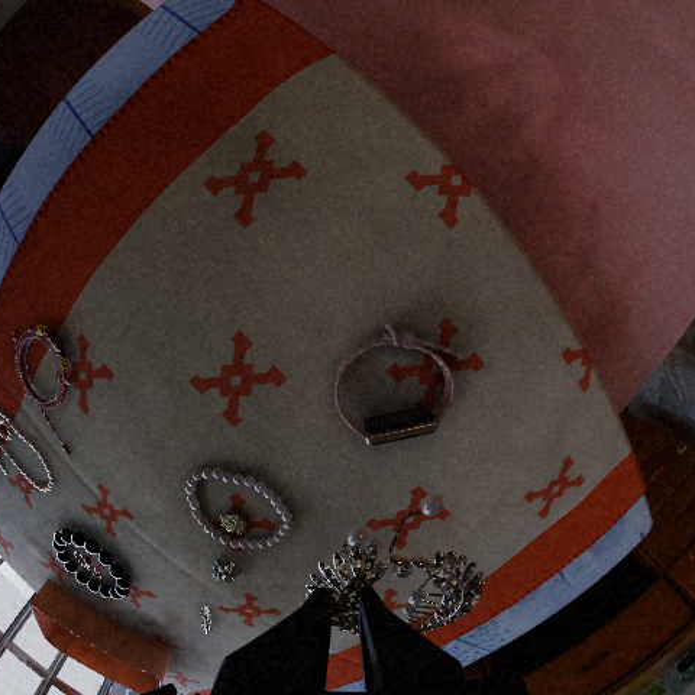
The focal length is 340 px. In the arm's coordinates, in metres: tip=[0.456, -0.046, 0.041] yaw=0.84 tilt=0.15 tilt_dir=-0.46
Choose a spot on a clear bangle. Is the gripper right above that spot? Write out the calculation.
Clear bangle: pixel (25, 377)
Going straight down, the gripper lands at: (341, 479)
Error right in the picture ≈ -0.249 m
Error up in the picture ≈ 0.065 m
Picture right, in the arm's axes = (cos(yaw), sin(yaw)) = (cos(0.84), sin(0.84)) = (0.667, 0.745)
Picture up, in the arm's axes = (-sin(yaw), cos(yaw)) = (-0.745, 0.667)
Move = error right * picture right + error up * picture up = -0.249 * (0.667, 0.745) + 0.065 * (-0.745, 0.667) = (-0.215, -0.142) m
New position = tip + move = (0.456, -0.046) + (-0.215, -0.142) = (0.241, -0.188) m
Length of the move = sqrt((-0.215)^2 + (-0.142)^2) = 0.258 m
Lined up (within 0.02 m)? 0.258 >= 0.02, so no
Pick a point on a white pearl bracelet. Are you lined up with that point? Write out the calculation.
White pearl bracelet: pixel (216, 474)
Going straight down, the gripper lands at: (341, 479)
Error right in the picture ≈ -0.081 m
Error up in the picture ≈ 0.005 m
Picture right, in the arm's axes = (cos(yaw), sin(yaw)) = (cos(0.84), sin(0.84)) = (0.667, 0.745)
Picture up, in the arm's axes = (-sin(yaw), cos(yaw)) = (-0.745, 0.667)
Move = error right * picture right + error up * picture up = -0.081 * (0.667, 0.745) + 0.005 * (-0.745, 0.667) = (-0.058, -0.057) m
New position = tip + move = (0.456, -0.046) + (-0.058, -0.057) = (0.398, -0.103) m
Length of the move = sqrt((-0.058)^2 + (-0.057)^2) = 0.081 m
Lined up (within 0.02 m)? 0.081 >= 0.02, so no
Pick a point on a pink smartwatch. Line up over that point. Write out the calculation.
Pink smartwatch: pixel (427, 423)
Going straight down, the gripper lands at: (341, 479)
Error right in the picture ≈ 0.048 m
Error up in the picture ≈ 0.048 m
Picture right, in the arm's axes = (cos(yaw), sin(yaw)) = (cos(0.84), sin(0.84)) = (0.667, 0.745)
Picture up, in the arm's axes = (-sin(yaw), cos(yaw)) = (-0.745, 0.667)
Move = error right * picture right + error up * picture up = 0.048 * (0.667, 0.745) + 0.048 * (-0.745, 0.667) = (-0.004, 0.068) m
New position = tip + move = (0.456, -0.046) + (-0.004, 0.068) = (0.452, 0.022) m
Length of the move = sqrt((-0.004)^2 + 0.068^2) = 0.068 m
Lined up already (within 0.02 m)? 0.068 >= 0.02, so no
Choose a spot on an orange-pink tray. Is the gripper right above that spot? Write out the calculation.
Orange-pink tray: pixel (151, 662)
Going straight down, the gripper lands at: (341, 479)
Error right in the picture ≈ -0.220 m
Error up in the picture ≈ -0.270 m
Picture right, in the arm's axes = (cos(yaw), sin(yaw)) = (cos(0.84), sin(0.84)) = (0.667, 0.745)
Picture up, in the arm's axes = (-sin(yaw), cos(yaw)) = (-0.745, 0.667)
Move = error right * picture right + error up * picture up = -0.220 * (0.667, 0.745) + (-0.270) * (-0.745, 0.667) = (0.054, -0.344) m
New position = tip + move = (0.456, -0.046) + (0.054, -0.344) = (0.510, -0.390) m
Length of the move = sqrt(0.054^2 + (-0.344)^2) = 0.348 m
Lined up (within 0.02 m)? 0.348 >= 0.02, so no
